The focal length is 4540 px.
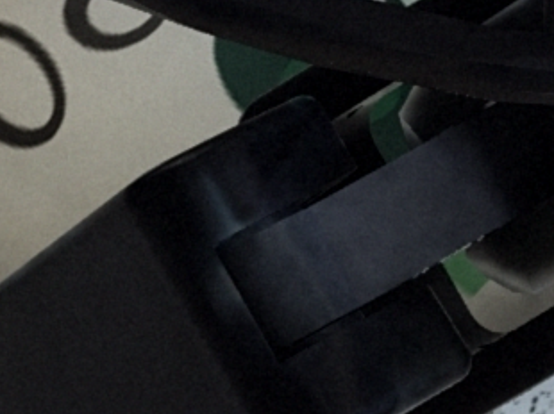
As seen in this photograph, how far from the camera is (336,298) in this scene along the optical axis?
37.0 cm

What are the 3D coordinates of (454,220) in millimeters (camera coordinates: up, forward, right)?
(-1, 378, 15)

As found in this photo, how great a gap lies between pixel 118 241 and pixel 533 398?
0.274 ft

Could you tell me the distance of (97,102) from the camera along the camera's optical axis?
45.9 cm

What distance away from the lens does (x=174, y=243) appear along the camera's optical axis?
1.206 feet

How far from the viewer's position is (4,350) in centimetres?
39.7

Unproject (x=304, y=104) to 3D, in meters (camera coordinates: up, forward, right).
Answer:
(0.009, 0.380, 0.002)

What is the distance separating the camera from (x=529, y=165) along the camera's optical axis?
0.38m

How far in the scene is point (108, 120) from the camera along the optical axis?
458 millimetres

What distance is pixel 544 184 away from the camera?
38.2 cm

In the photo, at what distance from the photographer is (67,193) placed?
0.46 meters

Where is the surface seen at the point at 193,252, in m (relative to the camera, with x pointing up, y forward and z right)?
(-0.004, 0.367, -0.007)

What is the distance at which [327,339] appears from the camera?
36.8 cm
